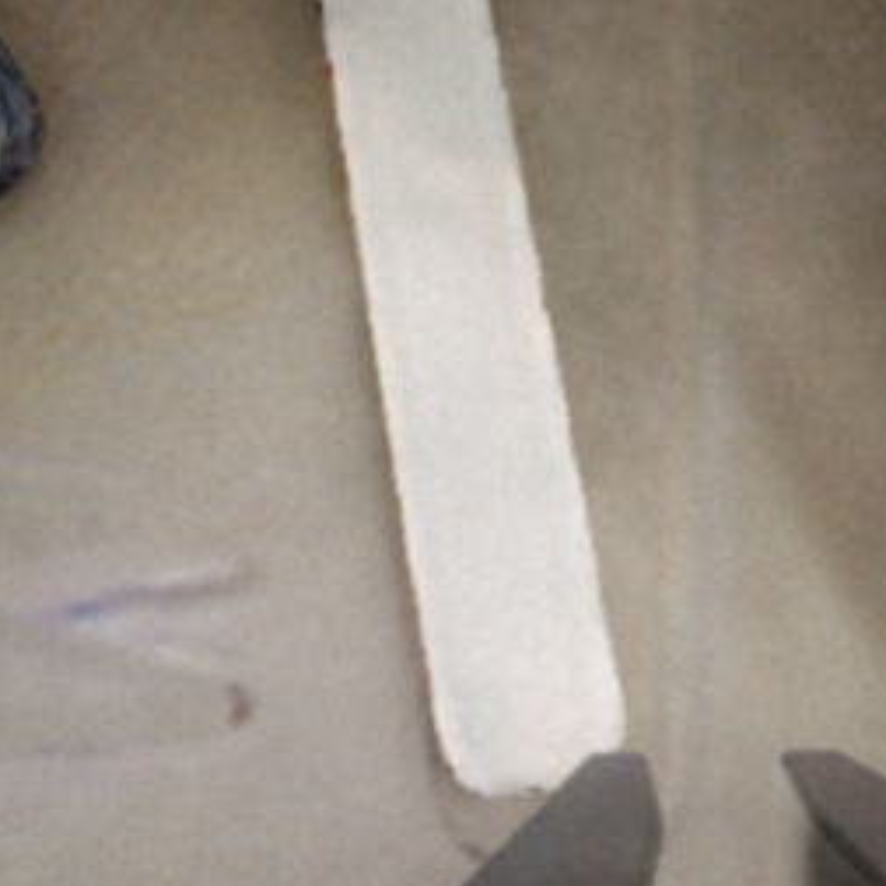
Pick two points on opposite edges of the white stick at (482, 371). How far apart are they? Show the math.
True span: about 1.8 cm
Opposite edges: (382, 388), (556, 359)
Span in the image = sqrt((556 - 382)^2 + (388 - 359)^2) = 176 px
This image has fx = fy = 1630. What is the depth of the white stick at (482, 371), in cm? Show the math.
Depth = focal length * true span / span in the image = 1630 * 1.8 / 176 = 16.7 cm
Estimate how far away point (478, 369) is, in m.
0.163
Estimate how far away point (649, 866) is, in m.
0.084
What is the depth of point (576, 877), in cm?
8.2
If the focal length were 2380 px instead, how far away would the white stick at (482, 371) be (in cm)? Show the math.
Depth = focal length * true span / span in the image = 2380 * 1.8 / 176 = 24.3 cm
